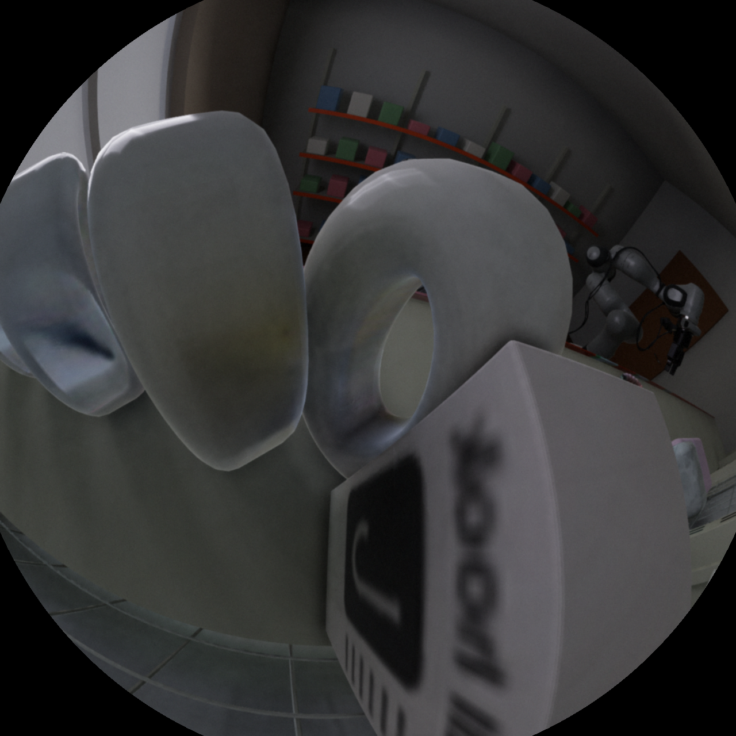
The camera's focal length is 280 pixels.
* **the spot at pixel column 84, row 239-the glossy white ring @ column 179, row 203 closer to camera:** glossy white ring @ column 179, row 203
* **depth gap the spot at pixel column 304, row 384 vs the spot at pixel column 148, row 384 (meters):** 0.035
* **the spot at pixel column 385, row 283 camera depth (meters):** 0.072
* **depth to the spot at pixel column 261, row 450 (meters):** 0.096
* **line length the glossy white ring @ column 179, row 203 to the spot at pixel column 386, row 506 (meters):** 0.080
* **camera-to-spot at pixel column 386, row 506 distance (meters):** 0.064
